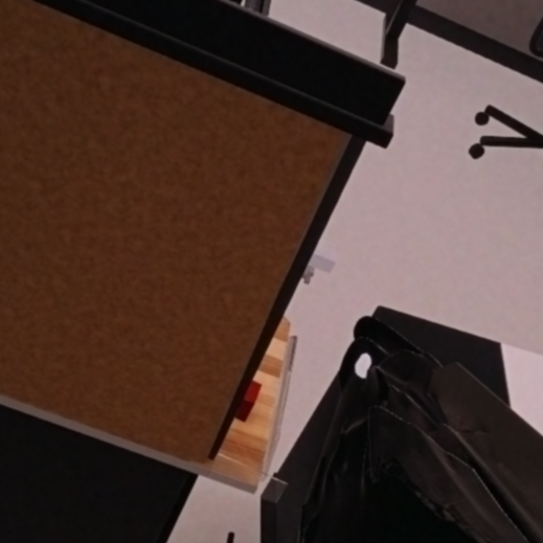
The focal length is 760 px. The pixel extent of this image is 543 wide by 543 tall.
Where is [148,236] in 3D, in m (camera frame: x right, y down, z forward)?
(-0.090, -0.025, 0.558)

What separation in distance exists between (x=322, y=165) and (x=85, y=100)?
16.1 cm

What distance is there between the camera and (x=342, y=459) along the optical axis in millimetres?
949

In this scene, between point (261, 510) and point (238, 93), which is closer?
point (238, 93)

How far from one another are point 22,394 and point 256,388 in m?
0.218

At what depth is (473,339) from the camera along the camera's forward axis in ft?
3.623

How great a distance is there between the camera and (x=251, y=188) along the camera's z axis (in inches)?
20.58

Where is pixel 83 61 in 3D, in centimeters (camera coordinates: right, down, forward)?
(-11.9, -13.3, 48.7)

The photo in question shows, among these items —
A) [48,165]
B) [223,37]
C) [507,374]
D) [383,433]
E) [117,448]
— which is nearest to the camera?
[223,37]

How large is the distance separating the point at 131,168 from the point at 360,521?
20.60 inches

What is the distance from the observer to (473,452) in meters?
0.825

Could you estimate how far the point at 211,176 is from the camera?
521mm

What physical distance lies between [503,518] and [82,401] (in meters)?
0.435

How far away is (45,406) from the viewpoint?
67.8 centimetres

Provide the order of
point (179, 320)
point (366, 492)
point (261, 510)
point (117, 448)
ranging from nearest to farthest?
point (179, 320), point (117, 448), point (366, 492), point (261, 510)

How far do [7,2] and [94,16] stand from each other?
56 millimetres

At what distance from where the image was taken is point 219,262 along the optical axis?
562 millimetres

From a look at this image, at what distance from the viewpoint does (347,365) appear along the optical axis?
101.9 cm

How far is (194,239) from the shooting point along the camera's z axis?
1.814ft

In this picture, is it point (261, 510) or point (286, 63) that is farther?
point (261, 510)

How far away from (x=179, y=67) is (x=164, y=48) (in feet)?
0.049

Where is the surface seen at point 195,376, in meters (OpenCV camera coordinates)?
(-0.063, 0.087, 0.631)

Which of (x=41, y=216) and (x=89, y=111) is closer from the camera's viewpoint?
(x=89, y=111)
